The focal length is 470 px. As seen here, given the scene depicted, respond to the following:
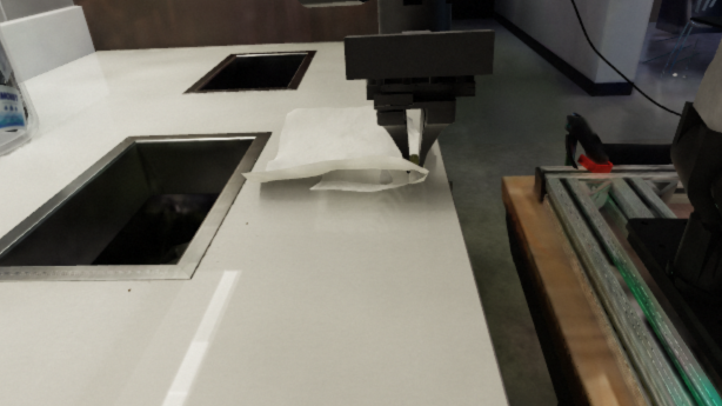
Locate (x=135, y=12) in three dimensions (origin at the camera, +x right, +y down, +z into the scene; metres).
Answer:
(-0.508, -0.429, 1.062)

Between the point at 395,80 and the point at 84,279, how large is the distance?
10.78 inches

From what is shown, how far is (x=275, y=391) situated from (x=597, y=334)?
29.9 centimetres

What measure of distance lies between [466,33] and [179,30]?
976mm

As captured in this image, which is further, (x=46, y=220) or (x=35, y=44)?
(x=35, y=44)

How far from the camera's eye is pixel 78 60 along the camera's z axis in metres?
1.03

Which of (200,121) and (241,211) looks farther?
(200,121)

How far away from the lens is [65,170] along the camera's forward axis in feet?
1.72

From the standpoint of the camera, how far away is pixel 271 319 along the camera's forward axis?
30.2 centimetres

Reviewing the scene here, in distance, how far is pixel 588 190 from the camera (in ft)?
1.84

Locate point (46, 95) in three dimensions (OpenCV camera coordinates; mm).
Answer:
(-531, -180, 795)

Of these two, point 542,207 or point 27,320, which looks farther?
point 542,207

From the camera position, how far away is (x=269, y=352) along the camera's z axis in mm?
277

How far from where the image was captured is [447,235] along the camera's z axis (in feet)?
1.23

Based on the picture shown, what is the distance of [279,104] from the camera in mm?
693

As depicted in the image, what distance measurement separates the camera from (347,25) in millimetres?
1054

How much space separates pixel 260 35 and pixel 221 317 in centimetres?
90.5
